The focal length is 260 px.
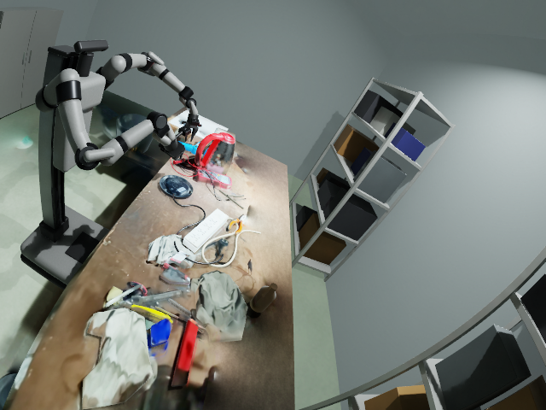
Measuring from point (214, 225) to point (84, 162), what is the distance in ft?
1.75

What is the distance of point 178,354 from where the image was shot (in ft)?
1.79

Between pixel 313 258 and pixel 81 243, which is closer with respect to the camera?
pixel 81 243

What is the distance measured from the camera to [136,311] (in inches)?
22.90

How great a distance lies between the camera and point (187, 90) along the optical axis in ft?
3.82

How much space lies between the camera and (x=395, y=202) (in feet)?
6.17

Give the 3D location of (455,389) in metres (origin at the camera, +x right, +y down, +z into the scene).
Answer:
(0.646, 0.652, 0.579)

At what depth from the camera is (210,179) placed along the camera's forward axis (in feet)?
3.91

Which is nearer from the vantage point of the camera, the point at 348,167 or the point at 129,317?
the point at 129,317

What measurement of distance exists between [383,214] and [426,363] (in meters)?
1.39

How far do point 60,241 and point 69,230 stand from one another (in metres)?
0.10

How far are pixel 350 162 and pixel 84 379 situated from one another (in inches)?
98.13

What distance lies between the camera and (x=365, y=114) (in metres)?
2.17

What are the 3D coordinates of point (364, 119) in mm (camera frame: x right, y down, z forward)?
(853, -798, 2195)

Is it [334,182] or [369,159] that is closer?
[369,159]

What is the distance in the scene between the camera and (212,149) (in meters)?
1.22

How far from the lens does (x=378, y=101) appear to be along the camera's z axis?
209.3cm
